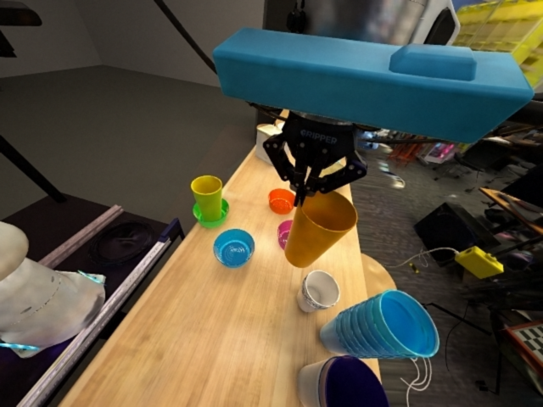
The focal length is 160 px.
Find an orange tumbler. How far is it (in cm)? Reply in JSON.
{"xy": [315, 236], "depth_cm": 22.8}
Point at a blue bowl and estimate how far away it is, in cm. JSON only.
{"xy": [237, 242], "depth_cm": 53.7}
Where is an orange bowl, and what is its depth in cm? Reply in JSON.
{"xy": [282, 197], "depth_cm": 71.8}
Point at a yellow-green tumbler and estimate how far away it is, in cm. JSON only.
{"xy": [210, 202], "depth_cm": 48.7}
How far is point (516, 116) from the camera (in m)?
0.068
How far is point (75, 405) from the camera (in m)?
0.280
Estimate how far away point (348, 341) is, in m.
0.287
